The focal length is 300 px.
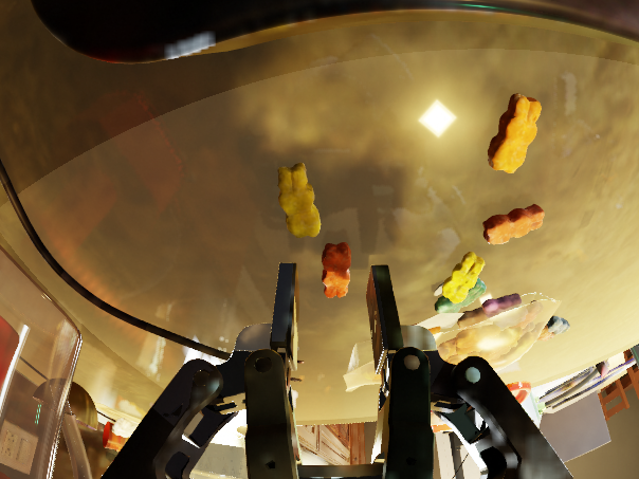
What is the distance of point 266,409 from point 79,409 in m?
0.457

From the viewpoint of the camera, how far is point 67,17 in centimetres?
3.2

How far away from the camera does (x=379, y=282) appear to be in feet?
0.356

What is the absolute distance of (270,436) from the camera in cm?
6.3

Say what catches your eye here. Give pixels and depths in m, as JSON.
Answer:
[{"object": "orange red gummy bear", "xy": [336, 270], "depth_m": 0.126}, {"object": "black power cord", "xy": [19, 207], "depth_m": 0.109}, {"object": "yellow gummy bear", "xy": [303, 218], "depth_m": 0.109}, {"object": "yellow-orange gummy bear", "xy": [504, 148], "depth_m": 0.087}]

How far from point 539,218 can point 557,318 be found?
12.0 centimetres

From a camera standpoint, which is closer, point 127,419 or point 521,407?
point 521,407

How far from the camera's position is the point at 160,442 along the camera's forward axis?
0.061 meters

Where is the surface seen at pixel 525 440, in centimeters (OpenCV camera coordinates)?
(5.7, 5.6, 5.8)

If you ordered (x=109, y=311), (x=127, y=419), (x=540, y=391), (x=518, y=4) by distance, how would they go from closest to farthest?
(x=518, y=4)
(x=109, y=311)
(x=127, y=419)
(x=540, y=391)

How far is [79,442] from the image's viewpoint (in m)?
0.172

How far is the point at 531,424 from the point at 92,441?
1066mm

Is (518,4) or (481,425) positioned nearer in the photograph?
(518,4)

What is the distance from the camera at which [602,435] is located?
58.1cm

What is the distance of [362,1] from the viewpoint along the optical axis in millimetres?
37

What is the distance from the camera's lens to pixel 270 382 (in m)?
0.078

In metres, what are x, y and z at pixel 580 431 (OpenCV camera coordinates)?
(0.985, 0.735, 0.674)

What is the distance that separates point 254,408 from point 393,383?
0.127ft
